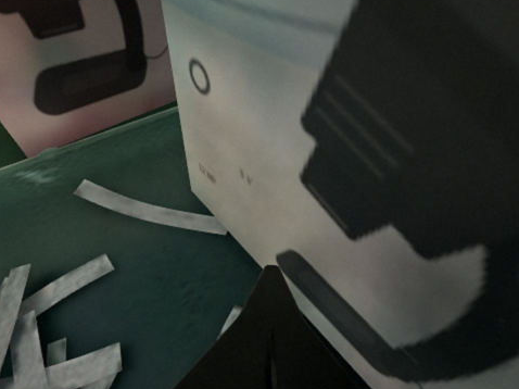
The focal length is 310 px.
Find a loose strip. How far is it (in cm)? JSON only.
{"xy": [140, 210], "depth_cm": 17.1}
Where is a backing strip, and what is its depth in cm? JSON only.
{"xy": [50, 292], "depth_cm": 14.0}
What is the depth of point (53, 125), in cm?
19.7
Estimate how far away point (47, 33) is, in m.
0.167
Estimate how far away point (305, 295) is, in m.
0.125
